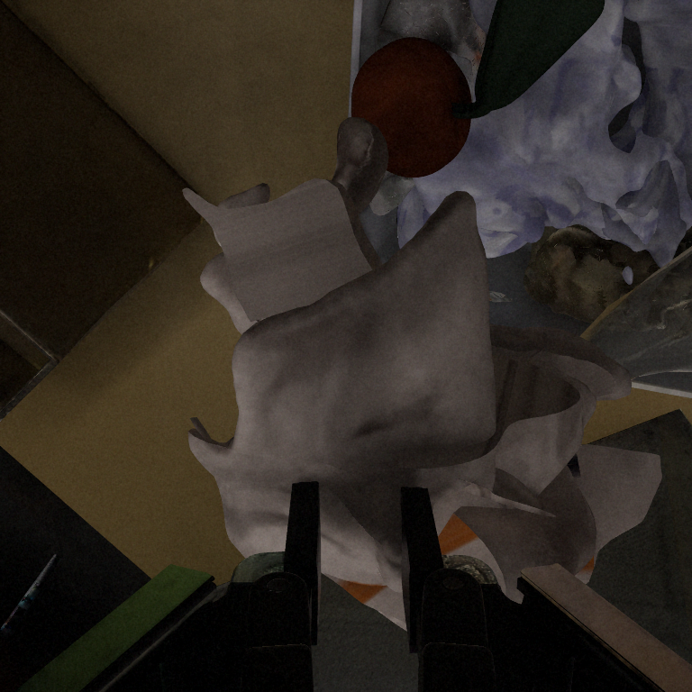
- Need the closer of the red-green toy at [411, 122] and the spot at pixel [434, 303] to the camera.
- the spot at pixel [434, 303]
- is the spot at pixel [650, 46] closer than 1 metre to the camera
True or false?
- true
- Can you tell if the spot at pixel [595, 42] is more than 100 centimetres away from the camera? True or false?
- false
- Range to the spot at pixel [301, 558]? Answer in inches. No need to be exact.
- approx. 6 inches
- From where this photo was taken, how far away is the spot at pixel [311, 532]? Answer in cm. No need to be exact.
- approx. 17 centimetres
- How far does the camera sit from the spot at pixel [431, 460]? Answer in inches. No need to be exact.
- approx. 8 inches
